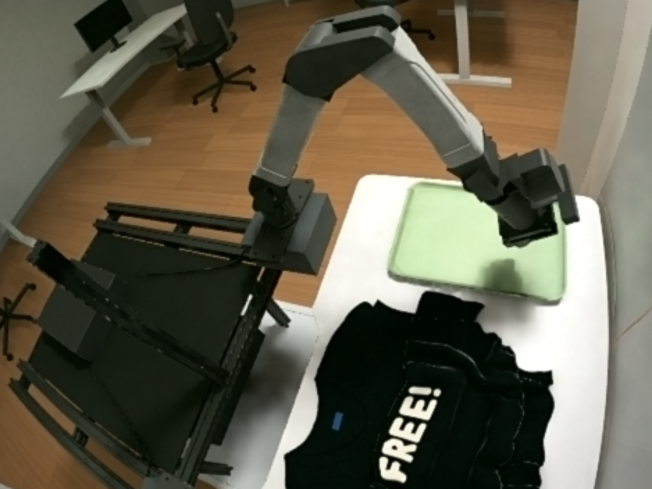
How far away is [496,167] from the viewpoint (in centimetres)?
45.2

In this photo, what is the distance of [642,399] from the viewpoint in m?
0.378

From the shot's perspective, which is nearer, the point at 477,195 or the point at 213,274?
the point at 477,195

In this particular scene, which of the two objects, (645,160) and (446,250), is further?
(446,250)

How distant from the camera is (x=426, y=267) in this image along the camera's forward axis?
739 mm

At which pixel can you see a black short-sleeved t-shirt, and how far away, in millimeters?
(474,436), 531 millimeters

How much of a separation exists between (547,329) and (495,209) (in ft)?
0.925

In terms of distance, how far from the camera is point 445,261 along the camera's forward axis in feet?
2.407

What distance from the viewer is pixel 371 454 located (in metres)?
0.561

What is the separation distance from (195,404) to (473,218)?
705mm

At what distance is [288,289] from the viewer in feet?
5.576

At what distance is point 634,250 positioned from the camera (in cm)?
52.7

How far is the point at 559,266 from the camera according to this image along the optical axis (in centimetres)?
65.2

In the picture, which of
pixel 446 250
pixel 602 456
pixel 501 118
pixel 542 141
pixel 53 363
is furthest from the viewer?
pixel 501 118

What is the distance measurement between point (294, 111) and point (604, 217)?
75.8 centimetres

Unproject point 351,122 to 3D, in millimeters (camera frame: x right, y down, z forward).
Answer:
(158, -775, 2285)

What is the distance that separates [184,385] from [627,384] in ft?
2.746

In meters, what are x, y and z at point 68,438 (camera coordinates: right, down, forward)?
(-0.616, 0.464, 0.658)
